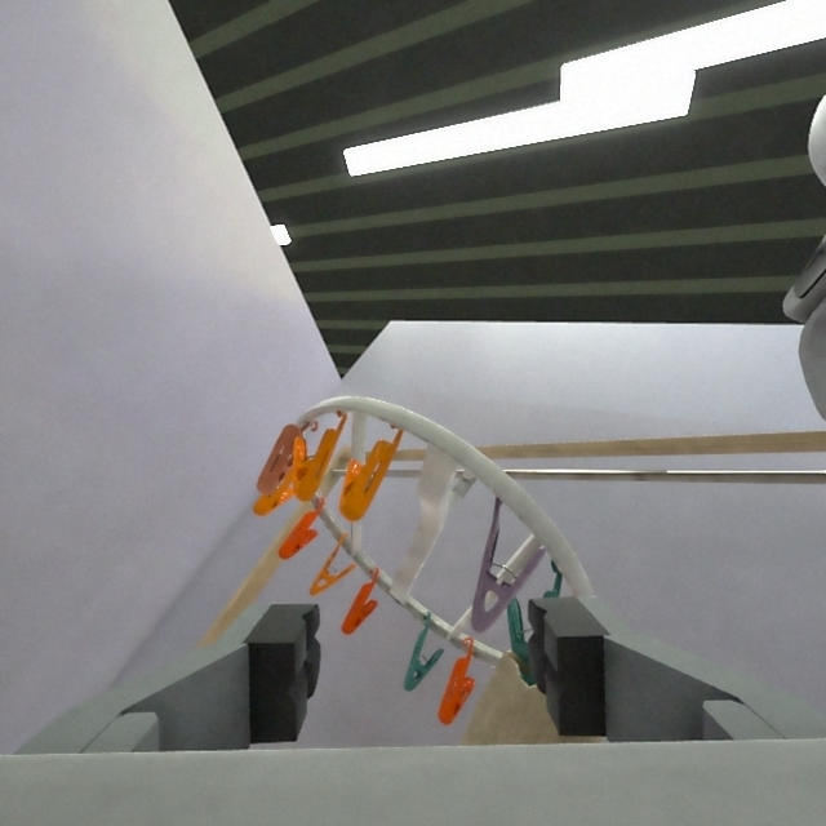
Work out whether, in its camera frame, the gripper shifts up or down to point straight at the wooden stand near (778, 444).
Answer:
To be aimed dead at the wooden stand near (778, 444), I should move in my camera view up.
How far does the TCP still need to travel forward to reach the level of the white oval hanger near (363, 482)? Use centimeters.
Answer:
Projected onto the approach axis, the distance from the fingertips to the white oval hanger comes to 14.0 centimetres.
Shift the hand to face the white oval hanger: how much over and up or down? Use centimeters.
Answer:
Aiming the tool tip at the white oval hanger without moving forward requires 3.3 centimetres to the left and 0.9 centimetres up.
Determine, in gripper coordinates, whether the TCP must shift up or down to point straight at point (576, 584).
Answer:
In the gripper's frame, the vertical direction toward point (576, 584) is down.
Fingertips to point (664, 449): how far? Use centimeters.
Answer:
The distance separating point (664, 449) from the fingertips is 33.2 centimetres.
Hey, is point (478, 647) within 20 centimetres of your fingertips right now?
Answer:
No.
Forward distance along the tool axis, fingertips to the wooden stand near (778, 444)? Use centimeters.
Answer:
Along where the gripper points, the separation between its tips and the wooden stand near (778, 444) is 20.2 centimetres.
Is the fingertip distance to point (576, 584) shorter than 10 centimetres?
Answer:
No.
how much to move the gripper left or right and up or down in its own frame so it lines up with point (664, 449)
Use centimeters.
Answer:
The alignment correction needed for point (664, 449) in the gripper frame is 22.0 centimetres to the right and 1.9 centimetres up.
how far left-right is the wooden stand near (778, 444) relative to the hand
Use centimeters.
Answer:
Compared with the fingertips, the wooden stand near (778, 444) sits off to the side by 27.8 centimetres to the right.
